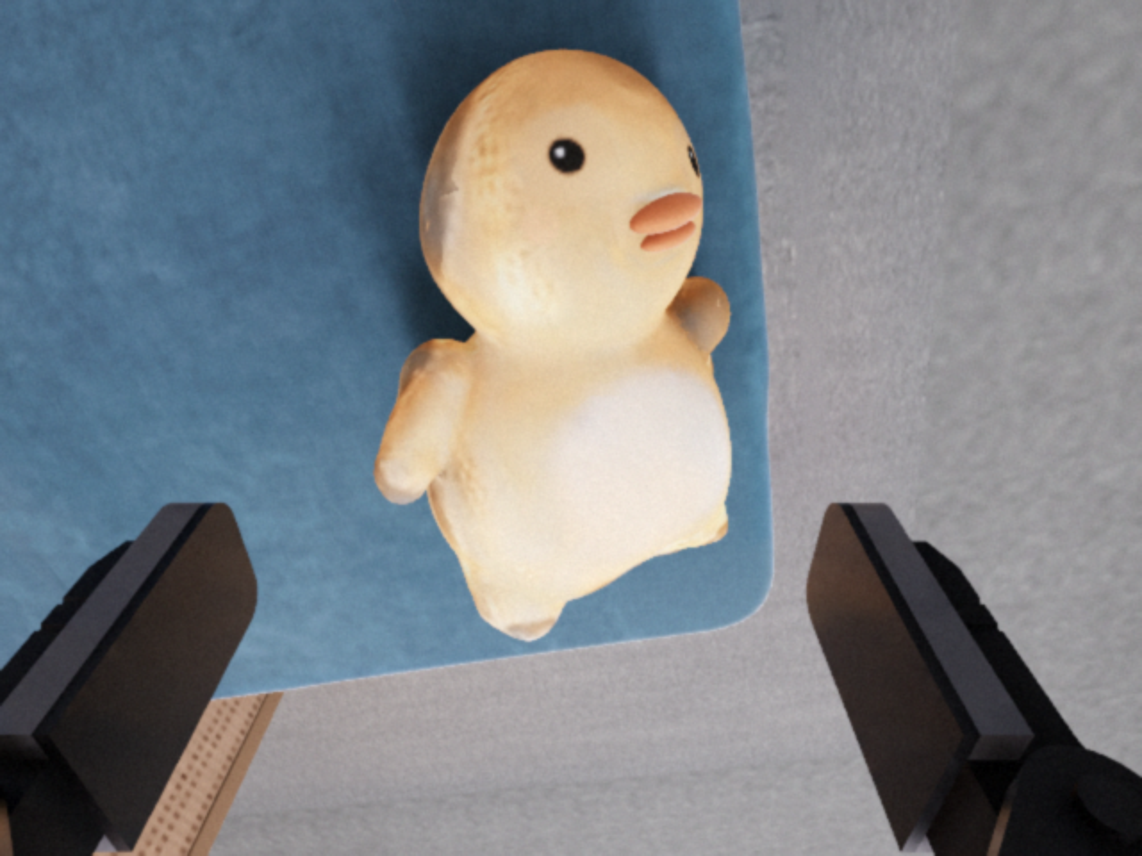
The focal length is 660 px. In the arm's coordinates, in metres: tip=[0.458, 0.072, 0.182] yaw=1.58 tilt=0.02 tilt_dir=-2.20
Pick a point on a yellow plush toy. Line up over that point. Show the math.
Yellow plush toy: at (573, 289)
Spot straight below the gripper: (556, 292)
Error right in the image ~ 0.005 m
Error up in the image ~ 0.001 m
Image right, in the arm's axes = (cos(yaw), sin(yaw)) = (cos(1.58), sin(1.58)) = (-0.009, 1.000)
Image up, in the arm's axes = (-sin(yaw), cos(yaw)) = (-1.000, -0.009)
Move = error right * image right + error up * image up = 0.005 * (-0.009, 1.000) + 0.001 * (-1.000, -0.009) = (-0.001, 0.005) m
Target = tip + move = (0.458, 0.072) + (-0.001, 0.005) = (0.457, 0.077) m
Distance to move = sqrt((-0.001)**2 + 0.005**2) = 0.005 m
Lined up to begin with (within 0.02 m)? 0.005 < 0.02, so yes
